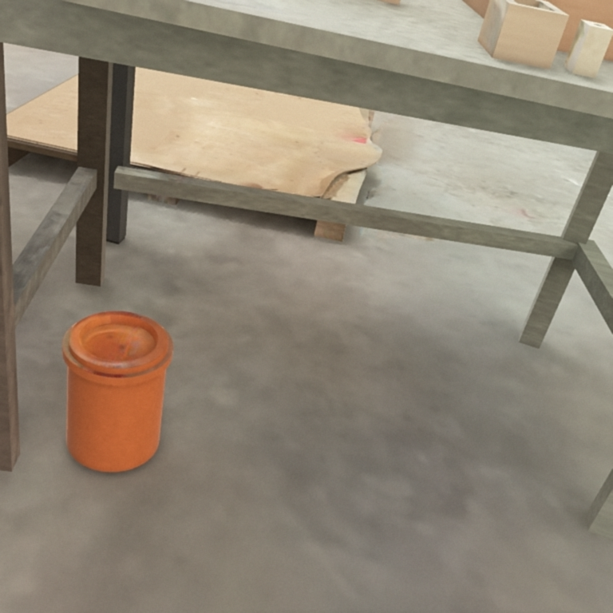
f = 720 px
Prompt: What's the distance from my viewpoint to the orange bucket at [127, 354], in meters?
Response: roughly 1.086 m

Prompt: Work out how far the spot at pixel [221, 194] is from the camera's viewpoint. In meters, please.
Response: roughly 1.472 m

Prompt: Looking from the camera, how much further away is the spot at pixel [53, 267] than the small hollow wooden cube at [534, 28], in meters?
Response: roughly 0.975 m

Prompt: I'm trying to figure out if the spot at pixel [474, 287] or the small upright wooden block at [598, 38] is closer to the camera. Which?
Response: the small upright wooden block at [598, 38]

